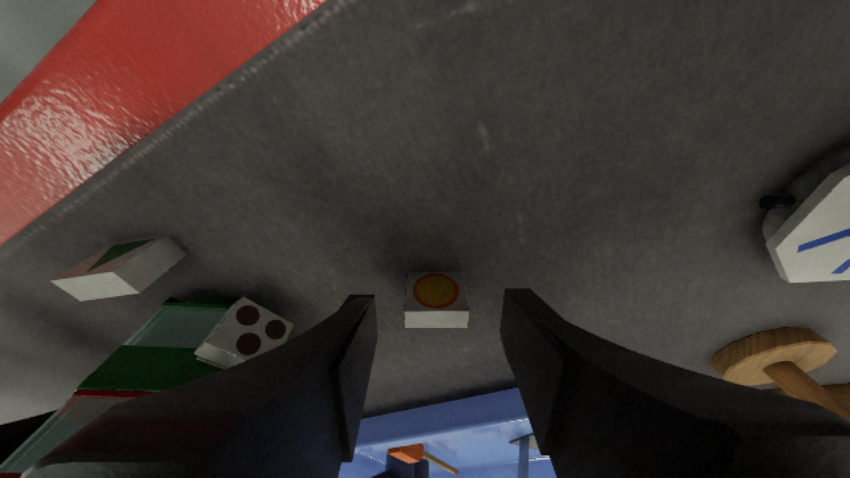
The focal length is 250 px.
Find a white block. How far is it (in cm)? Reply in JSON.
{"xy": [433, 303], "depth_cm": 11.6}
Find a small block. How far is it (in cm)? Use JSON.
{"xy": [122, 278], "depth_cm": 10.1}
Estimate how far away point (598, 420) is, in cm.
4.8
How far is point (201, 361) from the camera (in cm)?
11.1
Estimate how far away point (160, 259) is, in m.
0.114
